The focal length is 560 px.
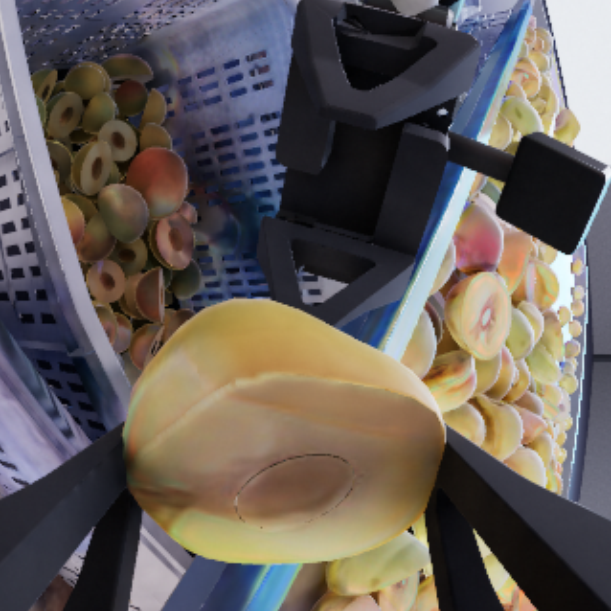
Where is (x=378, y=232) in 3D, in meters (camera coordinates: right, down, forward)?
(0.031, -0.031, 0.234)

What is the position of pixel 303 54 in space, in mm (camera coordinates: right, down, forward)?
(0, -79, 164)

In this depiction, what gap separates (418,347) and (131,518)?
26.7cm

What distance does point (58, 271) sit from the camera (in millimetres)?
314

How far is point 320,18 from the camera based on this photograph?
17.1 centimetres

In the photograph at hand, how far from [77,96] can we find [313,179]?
1.255 feet

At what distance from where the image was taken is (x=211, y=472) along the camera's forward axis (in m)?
0.10

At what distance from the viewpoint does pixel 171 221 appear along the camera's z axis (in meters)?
0.61

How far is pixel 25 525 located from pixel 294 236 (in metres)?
0.18

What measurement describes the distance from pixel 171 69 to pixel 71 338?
423mm

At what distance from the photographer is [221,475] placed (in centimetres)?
9.7

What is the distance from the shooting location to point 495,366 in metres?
0.41

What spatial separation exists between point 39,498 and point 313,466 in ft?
0.16

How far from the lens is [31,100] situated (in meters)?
0.28

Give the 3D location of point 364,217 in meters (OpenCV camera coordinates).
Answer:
(0.027, -0.041, 0.255)

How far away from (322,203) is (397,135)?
49 mm

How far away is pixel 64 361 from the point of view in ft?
1.21

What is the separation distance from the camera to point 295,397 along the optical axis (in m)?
0.09
